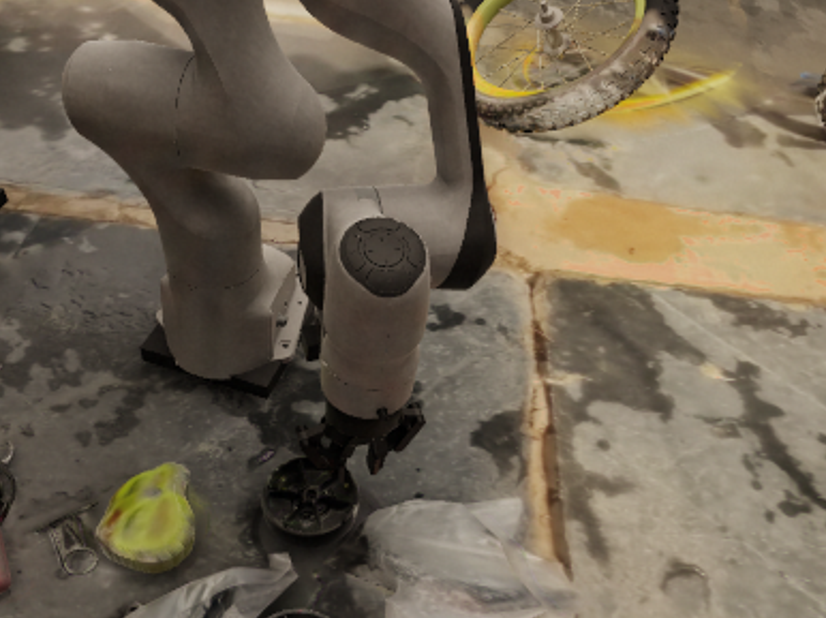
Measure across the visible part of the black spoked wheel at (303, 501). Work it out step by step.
Physical size ≈ 10.8 cm
Edges: (263, 489), (354, 517)
Size in the image = sqrt((354 - 263)^2 + (517 - 489)^2) = 95 px
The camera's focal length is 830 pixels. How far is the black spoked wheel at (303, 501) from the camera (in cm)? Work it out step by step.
Depth = focal length * physical size / size in the image = 830 * 10.8 / 95 = 94.4 cm
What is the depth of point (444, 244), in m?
0.730
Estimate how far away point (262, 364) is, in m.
1.044
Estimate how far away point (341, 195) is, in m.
0.719
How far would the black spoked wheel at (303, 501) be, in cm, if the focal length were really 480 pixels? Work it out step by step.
Depth = focal length * physical size / size in the image = 480 * 10.8 / 95 = 54.6 cm
